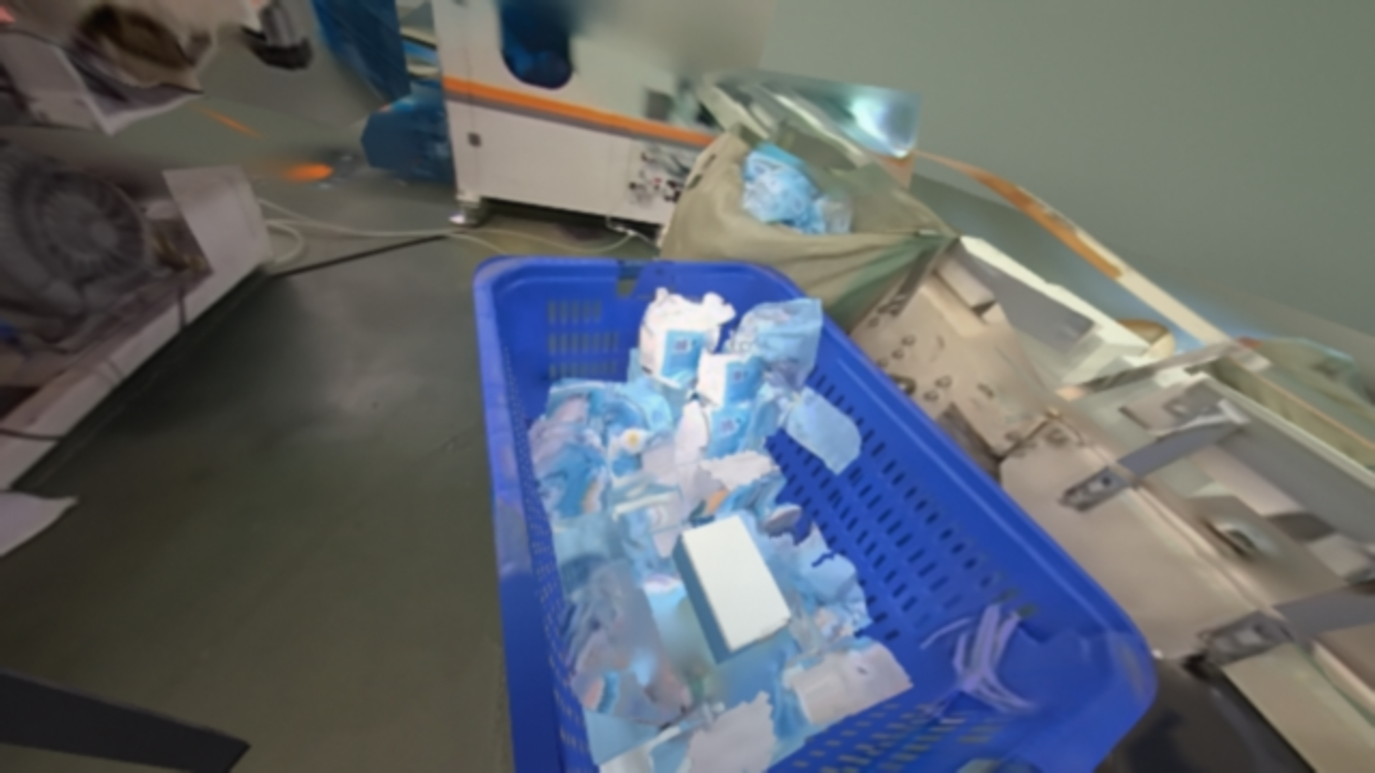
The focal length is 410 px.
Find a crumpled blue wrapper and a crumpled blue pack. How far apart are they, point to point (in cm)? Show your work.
Crumpled blue wrapper: at (643, 686), depth ≈ 37.5 cm
Crumpled blue pack: at (628, 411), depth ≈ 58.9 cm
Difference in the image plane ≈ 24.4 cm
Depth difference = 58.9 − 37.5 = 21.4 cm
Straight-line distance = √(difference in the image plane² + depth difference²) = √(24.4² + 21.4²) = 32.5 cm
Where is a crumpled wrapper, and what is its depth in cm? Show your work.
Pixel: (838, 600)
Edge pixels: (812, 612), (859, 584)
Size in pixels = √((859 − 812)² + (612 − 584)²) = 55 px
Actual size ≈ 7.8 cm
Depth = focal length × actual size ÷ size in pixels = 410 × 7.8 ÷ 55 = 58.1 cm
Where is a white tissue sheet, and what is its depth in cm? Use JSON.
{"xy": [727, 739], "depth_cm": 42.6}
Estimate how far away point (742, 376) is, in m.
0.685
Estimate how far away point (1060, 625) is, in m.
0.401
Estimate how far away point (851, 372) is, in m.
0.603
